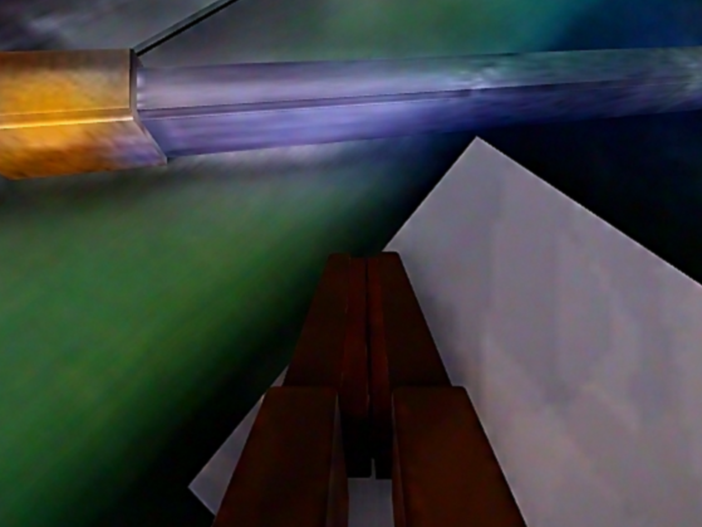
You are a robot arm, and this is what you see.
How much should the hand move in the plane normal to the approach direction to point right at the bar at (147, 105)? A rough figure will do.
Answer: left by 7 cm, up by 3 cm
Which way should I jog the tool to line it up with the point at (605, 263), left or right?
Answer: right
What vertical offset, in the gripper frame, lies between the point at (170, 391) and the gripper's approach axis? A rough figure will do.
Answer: down by 5 cm
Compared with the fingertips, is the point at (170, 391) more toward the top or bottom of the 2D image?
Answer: bottom
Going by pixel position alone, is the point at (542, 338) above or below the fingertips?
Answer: below
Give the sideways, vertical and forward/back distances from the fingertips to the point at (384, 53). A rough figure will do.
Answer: right by 1 cm, up by 5 cm, forward by 13 cm
